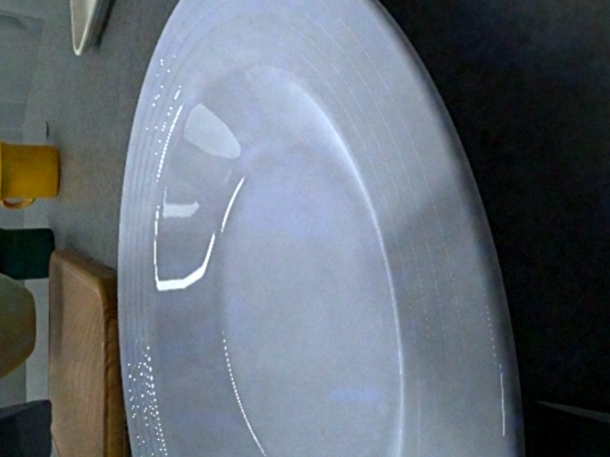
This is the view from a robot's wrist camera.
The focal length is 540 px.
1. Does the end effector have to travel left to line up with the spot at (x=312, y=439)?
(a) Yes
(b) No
b
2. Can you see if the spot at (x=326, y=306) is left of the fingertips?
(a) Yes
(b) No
b
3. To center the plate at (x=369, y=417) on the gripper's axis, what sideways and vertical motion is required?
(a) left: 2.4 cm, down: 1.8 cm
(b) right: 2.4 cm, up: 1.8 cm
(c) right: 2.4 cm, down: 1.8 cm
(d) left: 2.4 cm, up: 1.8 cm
c
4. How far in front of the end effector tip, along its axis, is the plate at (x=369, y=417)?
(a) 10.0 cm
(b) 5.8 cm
b
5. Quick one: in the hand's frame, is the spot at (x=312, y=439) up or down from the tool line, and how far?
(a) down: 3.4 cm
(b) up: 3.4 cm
a
